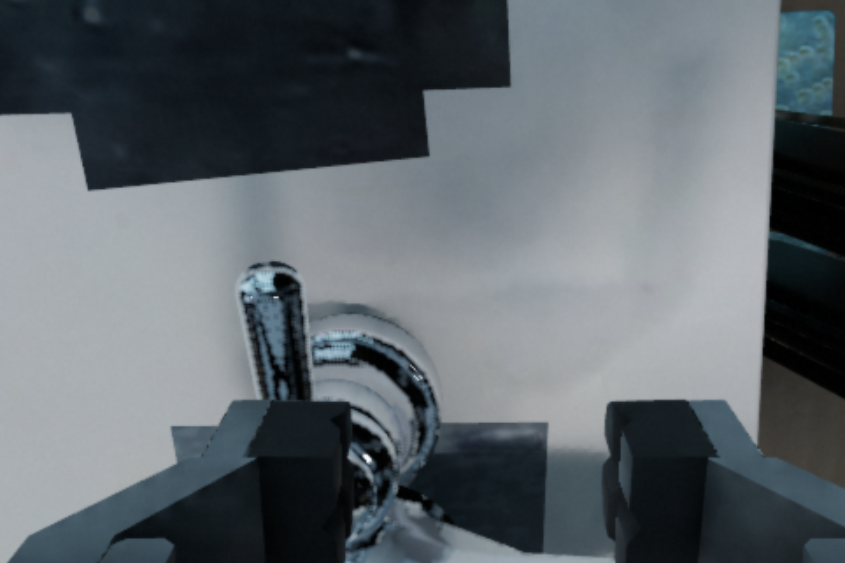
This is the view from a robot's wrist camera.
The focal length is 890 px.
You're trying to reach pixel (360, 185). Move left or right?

left

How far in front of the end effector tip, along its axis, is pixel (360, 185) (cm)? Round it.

15

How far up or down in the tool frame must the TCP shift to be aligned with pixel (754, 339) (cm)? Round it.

4 down

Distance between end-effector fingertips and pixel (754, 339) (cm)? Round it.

18

